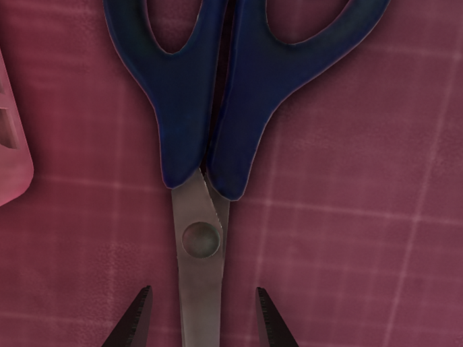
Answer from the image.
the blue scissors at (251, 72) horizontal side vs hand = Right.
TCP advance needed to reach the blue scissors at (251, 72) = 2 centimeters.
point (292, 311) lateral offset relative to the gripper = 3 centimeters to the right.
